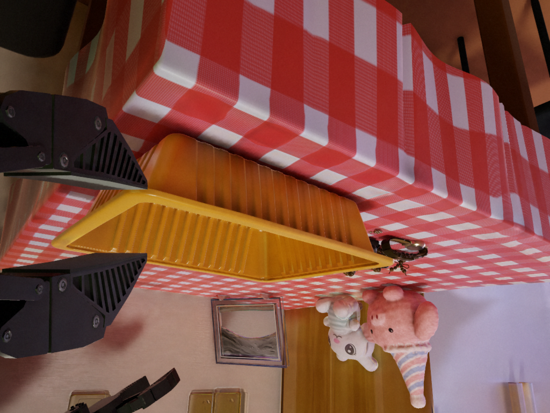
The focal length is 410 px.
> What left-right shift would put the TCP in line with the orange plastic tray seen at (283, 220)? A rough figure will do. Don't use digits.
Right by three inches.
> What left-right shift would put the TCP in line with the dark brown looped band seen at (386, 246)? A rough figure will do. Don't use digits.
Right by eight inches.
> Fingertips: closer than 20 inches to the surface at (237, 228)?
Yes.
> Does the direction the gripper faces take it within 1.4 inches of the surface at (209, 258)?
No.
